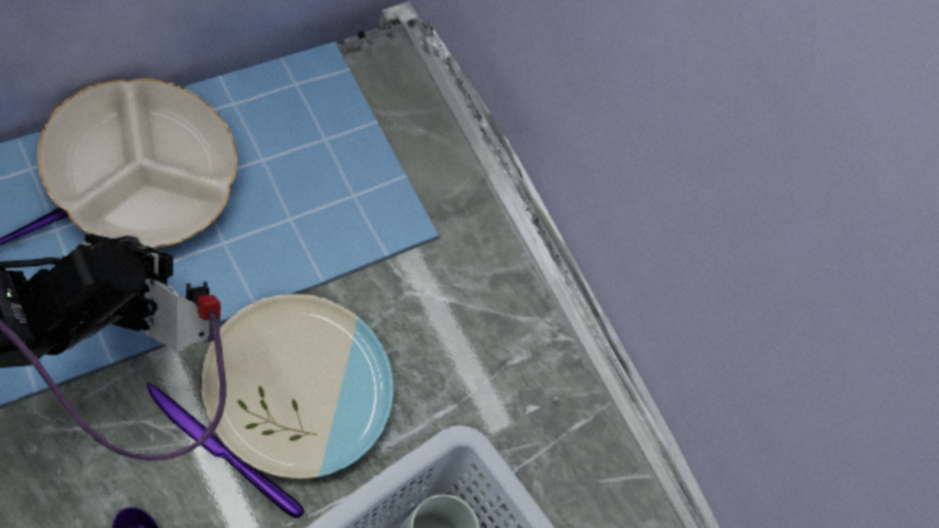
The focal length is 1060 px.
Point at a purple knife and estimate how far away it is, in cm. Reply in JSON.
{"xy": [275, 492], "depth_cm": 111.6}
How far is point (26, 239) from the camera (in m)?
1.17
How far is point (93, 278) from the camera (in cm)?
90.2
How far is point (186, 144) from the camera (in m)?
1.24
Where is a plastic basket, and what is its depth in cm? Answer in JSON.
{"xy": [378, 495], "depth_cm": 102.3}
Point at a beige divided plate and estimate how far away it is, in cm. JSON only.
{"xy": [144, 179], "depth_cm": 120.8}
